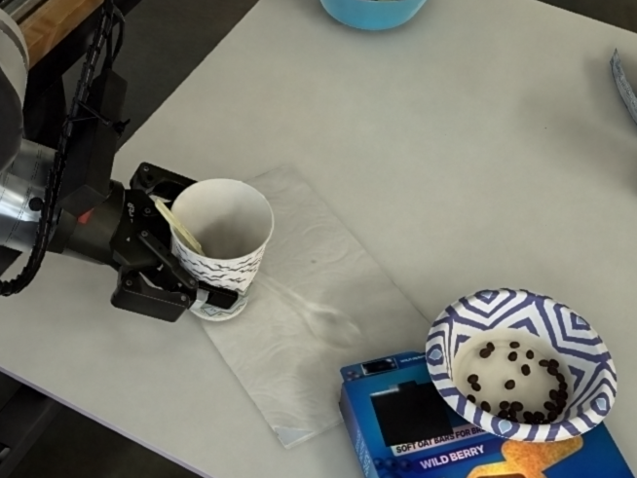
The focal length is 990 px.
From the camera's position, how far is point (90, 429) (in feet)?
5.439

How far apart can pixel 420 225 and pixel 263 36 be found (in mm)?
335

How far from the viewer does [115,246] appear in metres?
0.813

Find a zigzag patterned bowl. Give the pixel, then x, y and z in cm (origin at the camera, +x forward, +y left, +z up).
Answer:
(555, 335), at (84.7, -20.0, -8.1)

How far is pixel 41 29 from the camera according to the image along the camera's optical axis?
1.192 metres

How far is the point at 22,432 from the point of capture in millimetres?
1597

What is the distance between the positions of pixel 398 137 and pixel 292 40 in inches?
7.81

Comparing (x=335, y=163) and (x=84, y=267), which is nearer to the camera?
(x=84, y=267)

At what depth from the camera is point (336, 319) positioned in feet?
3.010

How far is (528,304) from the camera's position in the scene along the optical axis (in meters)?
0.850

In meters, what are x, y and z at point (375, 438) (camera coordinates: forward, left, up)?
(0.797, -0.045, -0.158)

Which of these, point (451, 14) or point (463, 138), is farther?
point (451, 14)

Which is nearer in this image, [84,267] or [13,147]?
[13,147]

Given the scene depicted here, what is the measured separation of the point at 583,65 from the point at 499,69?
0.343 feet

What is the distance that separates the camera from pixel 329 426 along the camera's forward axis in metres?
0.847

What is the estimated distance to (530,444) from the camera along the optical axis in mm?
803

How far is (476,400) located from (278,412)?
0.548ft

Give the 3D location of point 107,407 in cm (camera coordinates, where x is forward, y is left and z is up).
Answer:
(84.6, 17.9, -14.3)
